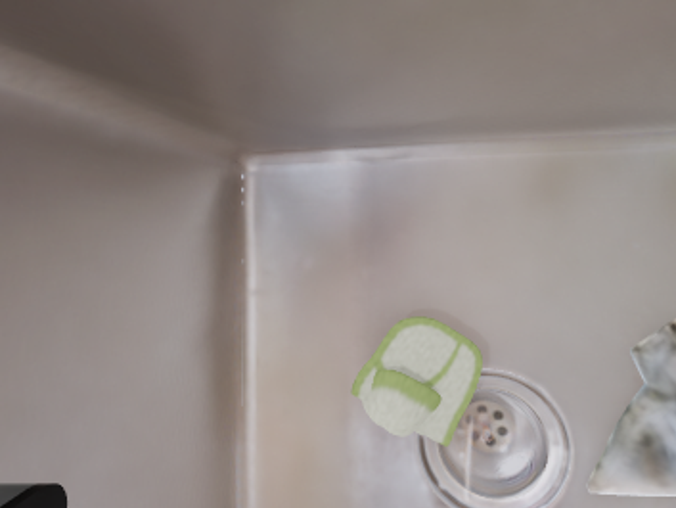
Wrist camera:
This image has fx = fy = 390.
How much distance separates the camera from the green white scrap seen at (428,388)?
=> 28.2 cm
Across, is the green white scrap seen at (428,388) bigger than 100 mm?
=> Nope
